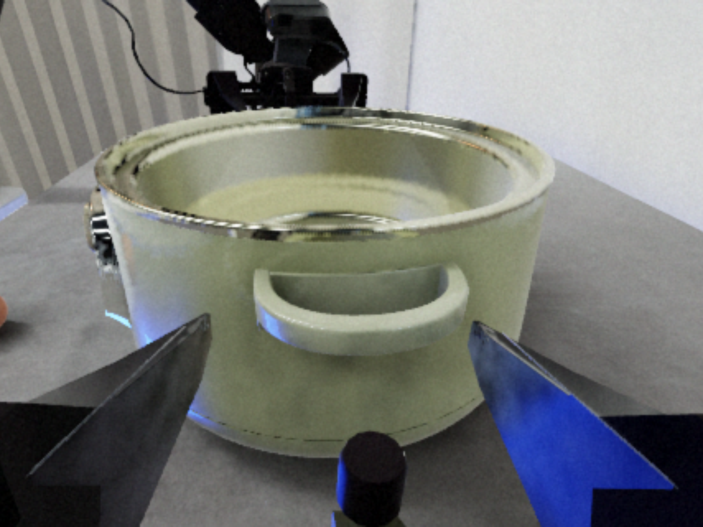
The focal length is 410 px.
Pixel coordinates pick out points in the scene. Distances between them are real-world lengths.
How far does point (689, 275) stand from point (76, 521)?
472 mm

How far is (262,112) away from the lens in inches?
12.90

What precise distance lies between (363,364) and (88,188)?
1.824ft

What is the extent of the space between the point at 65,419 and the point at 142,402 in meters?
0.025

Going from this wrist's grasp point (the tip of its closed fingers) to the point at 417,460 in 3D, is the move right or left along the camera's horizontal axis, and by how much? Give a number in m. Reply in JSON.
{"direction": "right", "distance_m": 0.037}

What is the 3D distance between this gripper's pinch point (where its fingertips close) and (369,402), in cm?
4.9

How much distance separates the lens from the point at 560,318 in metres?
0.323

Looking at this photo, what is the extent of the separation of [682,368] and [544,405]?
0.247 meters

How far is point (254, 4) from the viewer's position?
446 millimetres

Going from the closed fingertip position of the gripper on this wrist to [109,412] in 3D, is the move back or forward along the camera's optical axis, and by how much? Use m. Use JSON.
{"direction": "back", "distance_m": 0.058}

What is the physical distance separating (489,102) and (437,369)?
0.918 m

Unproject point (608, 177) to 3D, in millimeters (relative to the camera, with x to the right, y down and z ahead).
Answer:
(370, -125, 607)

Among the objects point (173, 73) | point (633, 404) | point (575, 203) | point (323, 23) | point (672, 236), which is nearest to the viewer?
point (633, 404)

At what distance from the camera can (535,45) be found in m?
0.764

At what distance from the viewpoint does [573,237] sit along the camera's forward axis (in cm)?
44.7

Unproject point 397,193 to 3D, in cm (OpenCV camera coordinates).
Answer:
(3.8, -5.8, 34.5)

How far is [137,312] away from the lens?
19.0 cm

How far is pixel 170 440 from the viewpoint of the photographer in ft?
0.361

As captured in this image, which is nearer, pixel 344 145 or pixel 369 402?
pixel 369 402

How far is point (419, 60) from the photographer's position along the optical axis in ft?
4.732

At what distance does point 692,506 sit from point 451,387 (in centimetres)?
11.9

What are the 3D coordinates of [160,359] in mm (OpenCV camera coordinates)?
(-48, 24, 101)

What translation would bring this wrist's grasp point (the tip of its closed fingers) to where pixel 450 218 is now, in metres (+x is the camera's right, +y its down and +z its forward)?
(0.038, -0.039, 0.005)

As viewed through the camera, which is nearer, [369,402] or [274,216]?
[369,402]

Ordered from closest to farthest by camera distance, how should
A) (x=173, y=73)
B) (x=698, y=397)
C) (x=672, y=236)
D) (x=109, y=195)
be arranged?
(x=109, y=195), (x=698, y=397), (x=672, y=236), (x=173, y=73)

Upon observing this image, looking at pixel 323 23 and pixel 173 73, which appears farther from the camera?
pixel 173 73

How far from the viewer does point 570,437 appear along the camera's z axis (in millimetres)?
95
